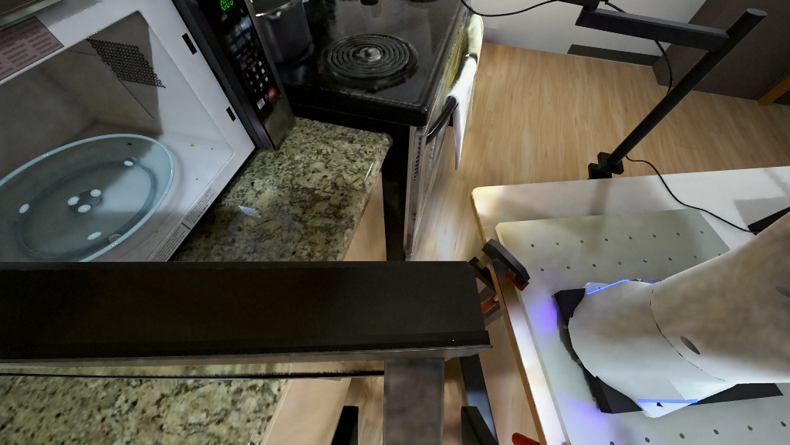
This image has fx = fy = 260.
What distance is the point at (581, 344) from the robot's fingertips?
0.385 m

How far from the tips of my gripper is the point at (218, 249)?
0.408 m

vertical offset of the point at (736, 260) from the tool axis in the gripper frame?
Up by 0.076 m

Should the TCP slide left or right to align with the point at (736, 260)?
Right

Question for the scene: gripper goes 0.04 m ahead in its facing direction — is the point at (736, 260) still beyond it?
Yes

